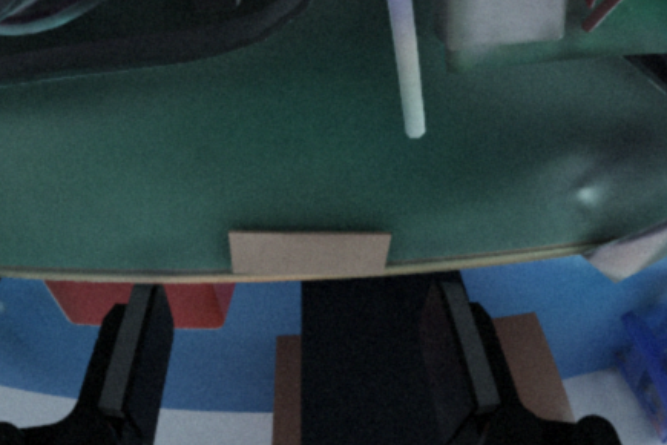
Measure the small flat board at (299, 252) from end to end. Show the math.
Physical size ≈ 4.6 cm
Edges: (230, 252), (387, 252)
Apparent size = 387 - 230 = 157 px
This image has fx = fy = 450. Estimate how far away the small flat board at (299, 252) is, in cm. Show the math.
Distance = focal length · physical size / apparent size = 450 · 4.6 / 157 = 13.2 cm
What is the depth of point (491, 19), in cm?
4.2
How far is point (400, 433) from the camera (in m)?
0.260
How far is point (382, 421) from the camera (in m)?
0.269
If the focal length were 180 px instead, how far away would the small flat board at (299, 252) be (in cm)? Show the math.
Distance = focal length · physical size / apparent size = 180 · 4.6 / 157 = 5.3 cm
